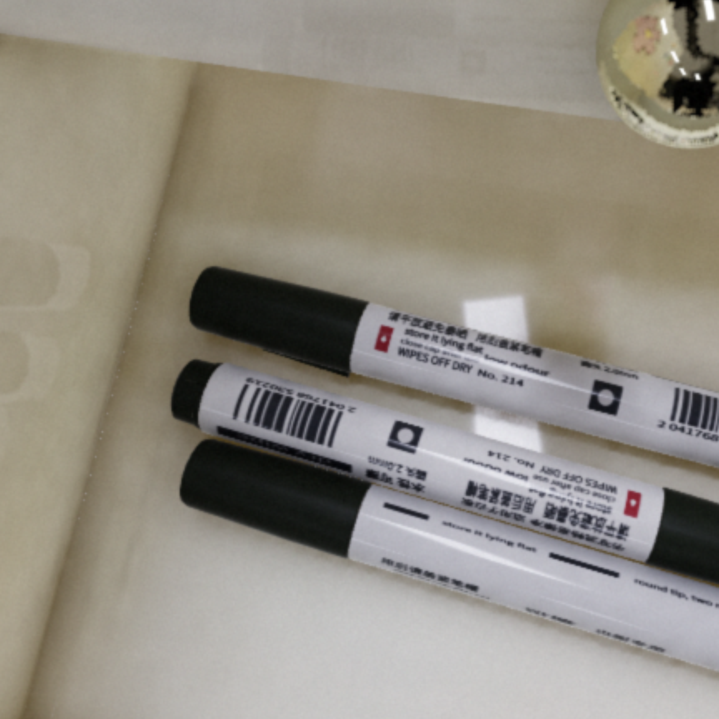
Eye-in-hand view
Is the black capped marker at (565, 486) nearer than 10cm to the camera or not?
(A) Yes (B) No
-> B
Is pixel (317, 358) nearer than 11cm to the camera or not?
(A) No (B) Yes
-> A
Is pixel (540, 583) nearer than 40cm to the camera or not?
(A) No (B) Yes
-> B
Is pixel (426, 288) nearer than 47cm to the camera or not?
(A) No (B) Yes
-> B
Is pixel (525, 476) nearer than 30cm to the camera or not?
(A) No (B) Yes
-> B
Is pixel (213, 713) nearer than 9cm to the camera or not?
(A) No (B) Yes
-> A
